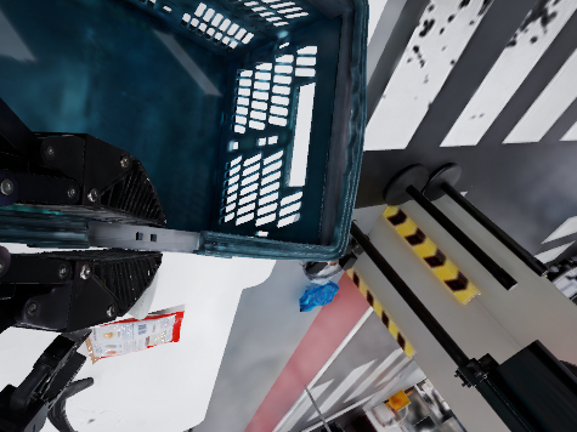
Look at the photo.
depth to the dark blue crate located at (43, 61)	28 centimetres.
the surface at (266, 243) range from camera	23 centimetres.
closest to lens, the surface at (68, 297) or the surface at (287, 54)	The surface at (68, 297).
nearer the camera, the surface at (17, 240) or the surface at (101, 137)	The surface at (17, 240).
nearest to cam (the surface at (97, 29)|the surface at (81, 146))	The surface at (81, 146).
